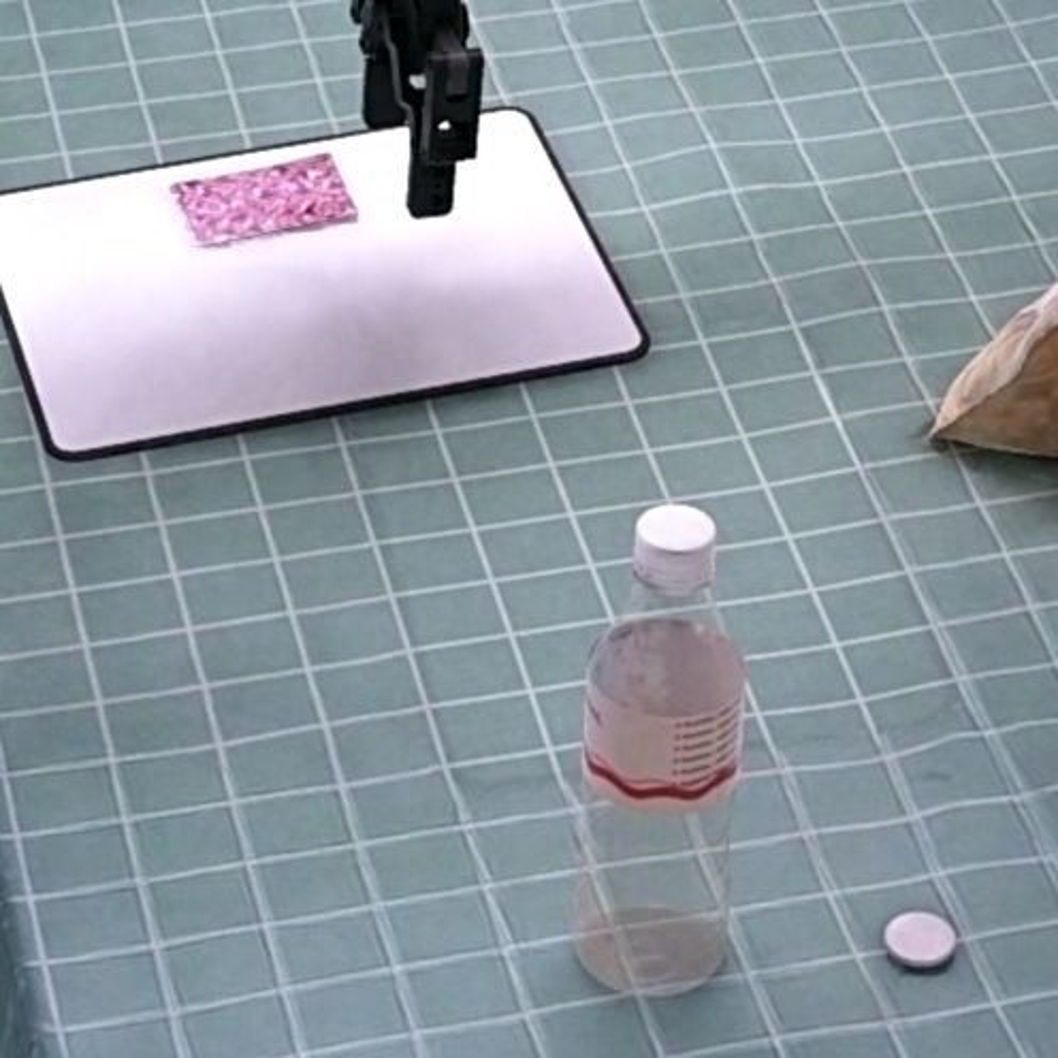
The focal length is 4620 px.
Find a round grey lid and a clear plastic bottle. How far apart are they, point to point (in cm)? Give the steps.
Round grey lid: pixel (933, 946), depth ≈ 191.0 cm
Clear plastic bottle: pixel (651, 939), depth ≈ 187.4 cm
Gap across the image ≈ 11.8 cm
Depth gap = 191.0 - 187.4 = 3.6 cm
Total distance = √(gap across the image² + depth gap²) = √(11.8² + 3.6²) = 12.3 cm
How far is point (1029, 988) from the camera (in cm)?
189.9
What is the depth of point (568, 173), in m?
2.382
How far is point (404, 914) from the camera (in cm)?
194.2
